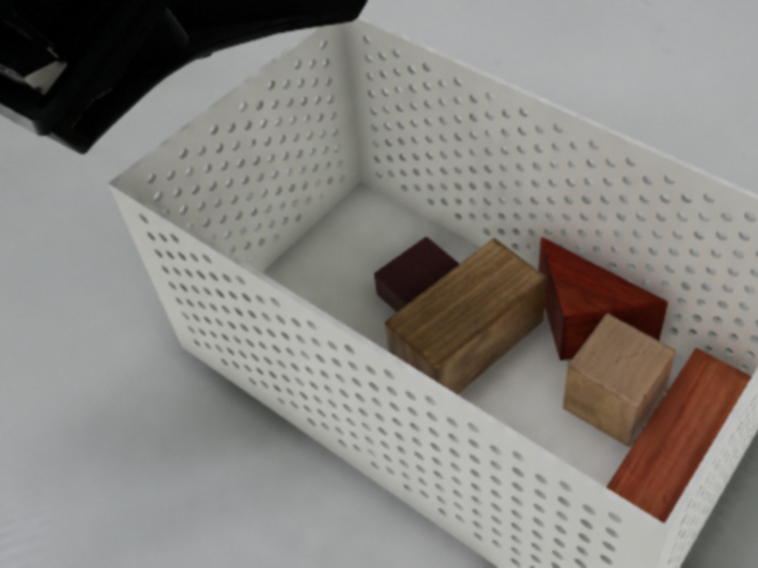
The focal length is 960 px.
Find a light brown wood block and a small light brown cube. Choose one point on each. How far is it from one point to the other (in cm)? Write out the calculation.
Light brown wood block: at (448, 342), depth ≈ 35.3 cm
Small light brown cube: at (618, 353), depth ≈ 34.9 cm
Difference across the image ≈ 6.2 cm
Depth difference = 35.3 - 34.9 = 0.4 cm
Total distance = √(difference across the image² + depth difference²) = √(6.2² + 0.4²) = 6.2 cm
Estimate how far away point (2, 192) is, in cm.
45.2
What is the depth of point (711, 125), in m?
0.479
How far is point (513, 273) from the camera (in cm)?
37.4
